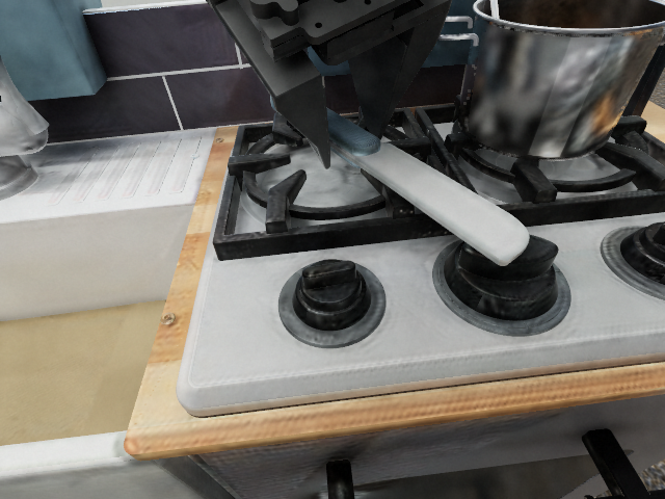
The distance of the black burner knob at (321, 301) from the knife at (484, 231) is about 7 cm.
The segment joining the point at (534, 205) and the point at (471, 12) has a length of 16 cm.
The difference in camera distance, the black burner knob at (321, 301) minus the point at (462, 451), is -7 cm.
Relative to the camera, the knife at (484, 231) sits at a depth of 15 cm.
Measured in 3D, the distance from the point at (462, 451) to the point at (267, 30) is 24 cm.
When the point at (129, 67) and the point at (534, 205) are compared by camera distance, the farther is the point at (129, 67).
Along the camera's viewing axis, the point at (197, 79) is 30 cm out.
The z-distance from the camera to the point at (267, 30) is 12 cm.
